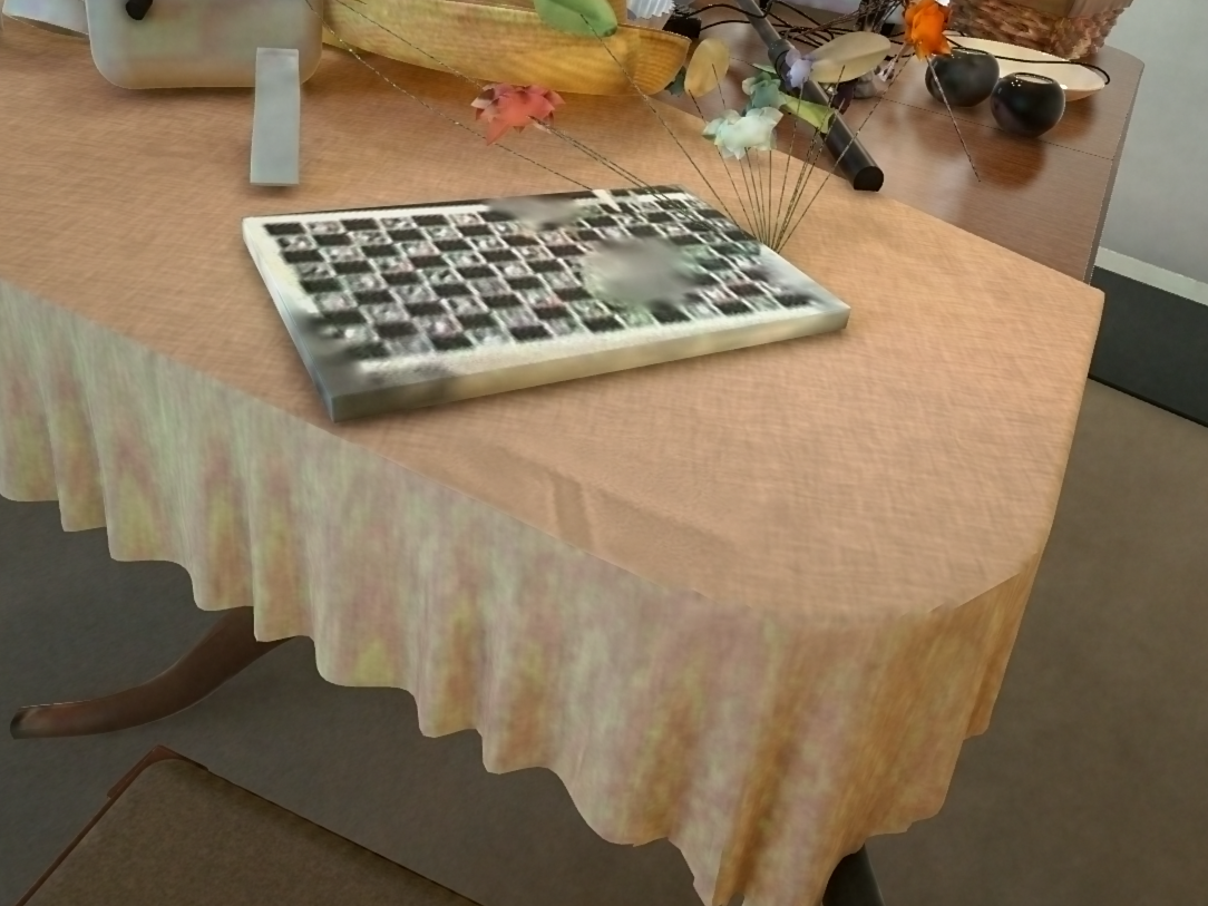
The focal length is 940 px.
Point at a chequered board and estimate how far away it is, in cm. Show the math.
Location: (665, 280)
Edge pixels: (283, 320), (813, 279)
Span in the image = sqrt((813 - 283)^2 + (320 - 279)^2) = 532 px
Actual span: about 29.5 cm
Distance = focal length * actual span / span in the image = 940 * 29.5 / 532 = 52.1 cm
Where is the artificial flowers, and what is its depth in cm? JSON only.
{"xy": [819, 65], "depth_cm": 68.2}
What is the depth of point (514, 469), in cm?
39.6
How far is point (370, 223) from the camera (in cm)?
53.9
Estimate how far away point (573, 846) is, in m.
1.075
